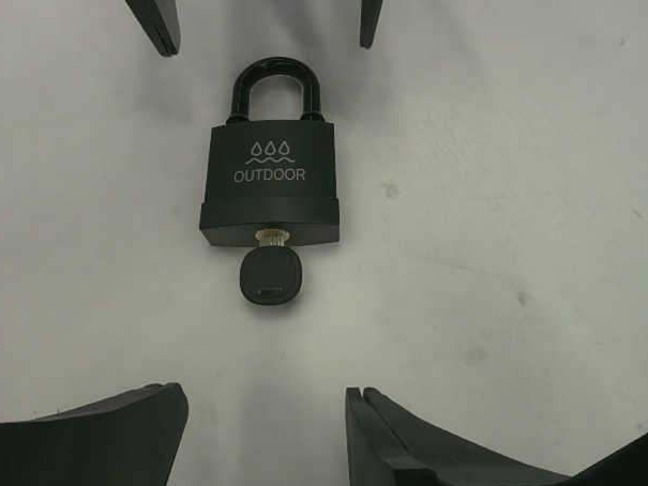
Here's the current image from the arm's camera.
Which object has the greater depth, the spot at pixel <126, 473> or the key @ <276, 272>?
The key @ <276, 272>.
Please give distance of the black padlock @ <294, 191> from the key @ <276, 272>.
3.3 centimetres.
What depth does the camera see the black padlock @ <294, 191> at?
17.3 centimetres.
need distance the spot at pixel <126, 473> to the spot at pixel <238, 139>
13.4 centimetres.
